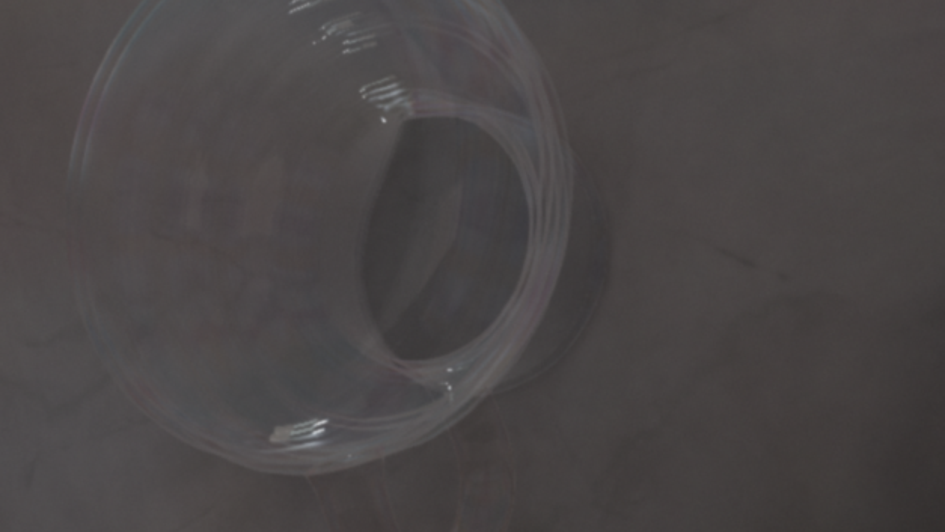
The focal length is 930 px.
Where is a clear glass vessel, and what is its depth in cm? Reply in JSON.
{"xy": [327, 118], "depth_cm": 15.9}
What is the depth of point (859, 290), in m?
0.205
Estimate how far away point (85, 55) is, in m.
0.339
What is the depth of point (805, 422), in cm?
20.9
